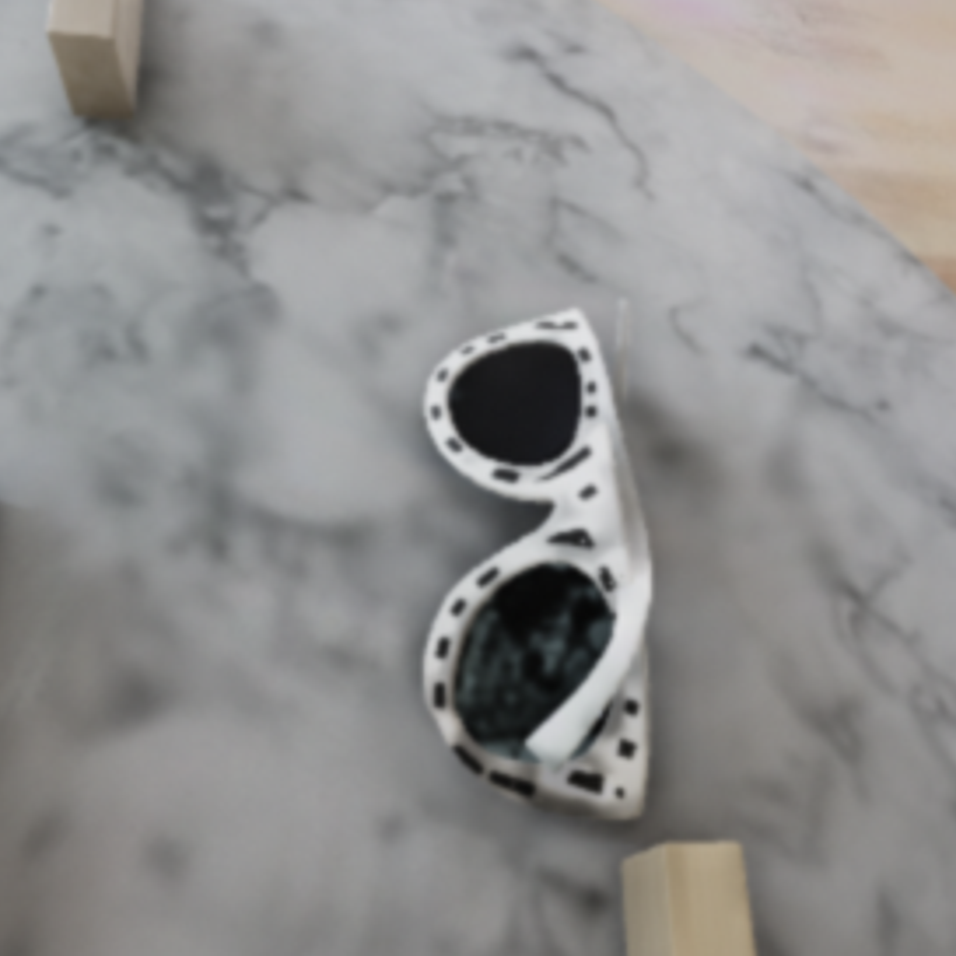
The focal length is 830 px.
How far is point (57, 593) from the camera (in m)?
0.164
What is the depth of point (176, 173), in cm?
22.6
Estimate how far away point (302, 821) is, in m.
0.154
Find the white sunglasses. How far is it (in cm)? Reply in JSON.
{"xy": [544, 684], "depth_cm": 16.7}
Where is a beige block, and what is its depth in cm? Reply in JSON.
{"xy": [82, 5], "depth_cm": 21.4}
